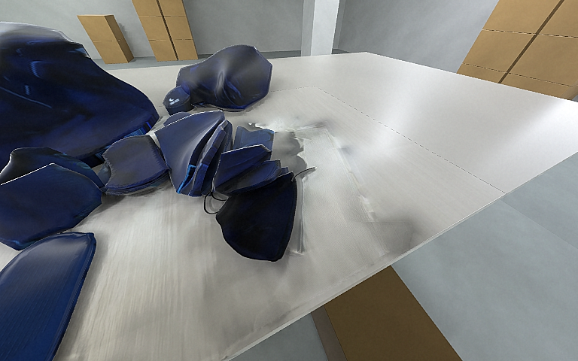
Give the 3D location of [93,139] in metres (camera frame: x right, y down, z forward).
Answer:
(-0.389, -0.082, 0.355)

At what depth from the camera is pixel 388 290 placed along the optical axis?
59.8 cm

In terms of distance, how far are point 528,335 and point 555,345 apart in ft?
0.288

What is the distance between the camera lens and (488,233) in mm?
1088

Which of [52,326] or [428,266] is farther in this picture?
[428,266]

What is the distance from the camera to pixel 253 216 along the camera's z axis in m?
0.234

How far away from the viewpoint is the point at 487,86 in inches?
30.45

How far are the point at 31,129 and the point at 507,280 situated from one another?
178.0 cm

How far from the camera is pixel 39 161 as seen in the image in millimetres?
264

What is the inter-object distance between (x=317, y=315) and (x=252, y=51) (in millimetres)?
1022

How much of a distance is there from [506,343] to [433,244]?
42.8 centimetres

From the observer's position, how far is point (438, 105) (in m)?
0.601

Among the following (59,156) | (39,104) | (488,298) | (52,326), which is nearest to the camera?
(52,326)

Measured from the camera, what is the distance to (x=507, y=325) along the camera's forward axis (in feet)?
2.522

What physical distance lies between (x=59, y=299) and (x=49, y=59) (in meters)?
0.431

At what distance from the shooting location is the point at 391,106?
23.18 inches

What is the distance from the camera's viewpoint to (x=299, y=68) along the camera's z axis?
936mm

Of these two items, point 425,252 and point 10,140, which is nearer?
point 10,140

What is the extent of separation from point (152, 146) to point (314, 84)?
637mm

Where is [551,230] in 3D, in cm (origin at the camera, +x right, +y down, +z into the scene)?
(163.5, 31.2, 111.2)

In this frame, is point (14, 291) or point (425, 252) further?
point (425, 252)

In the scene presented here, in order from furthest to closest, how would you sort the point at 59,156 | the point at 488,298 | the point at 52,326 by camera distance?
1. the point at 488,298
2. the point at 59,156
3. the point at 52,326

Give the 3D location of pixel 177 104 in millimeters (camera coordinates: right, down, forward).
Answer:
(-314, -216, 505)
